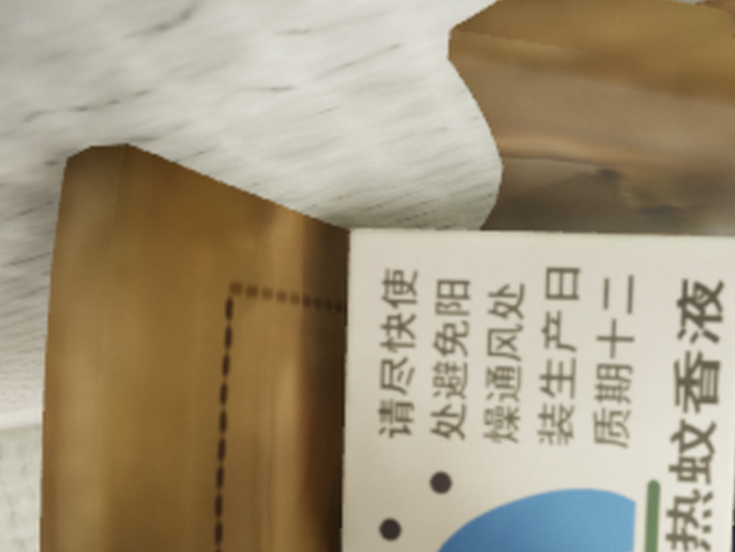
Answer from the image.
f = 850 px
**Question:** How far is the spot at pixel (94,192) from me, looking through this camera?
Options: 85 mm | 411 mm | 187 mm | 39 mm
**Answer:** 85 mm

**Question:** Can you tell how far the small printed box @ (603,529) is from the camera?
Options: 52 mm | 92 mm
**Answer:** 92 mm

**Question:** For this image, determine the depth of the spot at pixel (606,439).
Options: 212 mm | 319 mm | 93 mm | 141 mm
**Answer:** 93 mm

**Question:** Please report the distance between the lens and the spot at pixel (394,425).
Options: 174 mm | 59 mm | 101 mm
**Answer:** 101 mm

**Question:** depth of the spot at pixel (444,99)
Options: 89 mm | 619 mm | 325 mm | 170 mm
**Answer:** 89 mm

**Question:** The spot at pixel (367,494) and the spot at pixel (654,65): which is further from the camera?
Options: the spot at pixel (367,494) | the spot at pixel (654,65)
**Answer:** the spot at pixel (367,494)

**Question:** Say how far the spot at pixel (444,99) is from the small printed box @ (603,529).
Options: 50 mm | 85 mm
**Answer:** 50 mm

